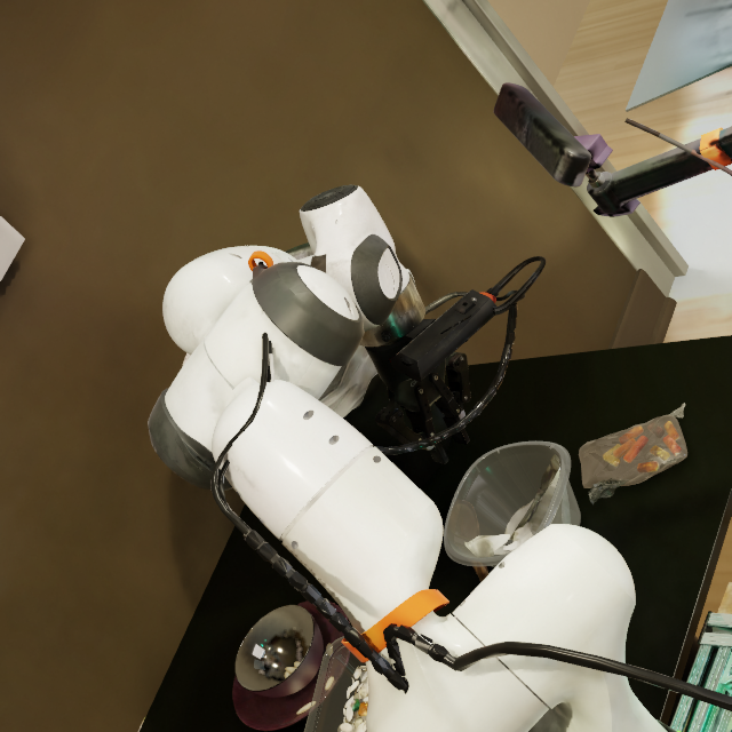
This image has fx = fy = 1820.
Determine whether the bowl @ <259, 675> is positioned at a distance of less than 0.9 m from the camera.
No.
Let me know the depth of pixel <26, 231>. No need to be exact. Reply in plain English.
I'd say 2.3 m.
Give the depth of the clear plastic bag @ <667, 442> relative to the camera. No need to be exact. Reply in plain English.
Its depth is about 2.1 m.
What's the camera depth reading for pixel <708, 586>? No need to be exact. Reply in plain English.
Maybe 2.0 m.
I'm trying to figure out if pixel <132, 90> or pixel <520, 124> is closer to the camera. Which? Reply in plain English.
Going with pixel <520, 124>.
